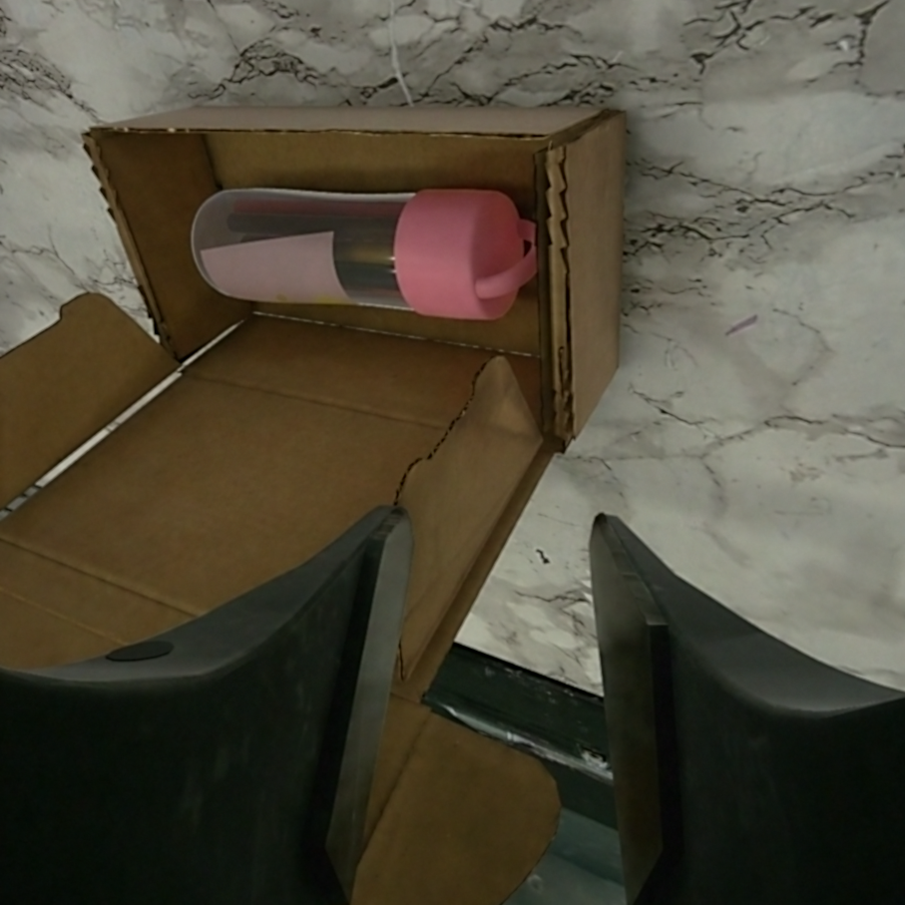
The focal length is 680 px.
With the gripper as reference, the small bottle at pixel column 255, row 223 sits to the left.
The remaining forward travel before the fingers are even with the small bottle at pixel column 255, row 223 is 13.4cm.
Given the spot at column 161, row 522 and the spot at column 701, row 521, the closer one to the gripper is the spot at column 161, row 522.
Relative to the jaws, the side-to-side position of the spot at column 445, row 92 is 2.4cm to the left.
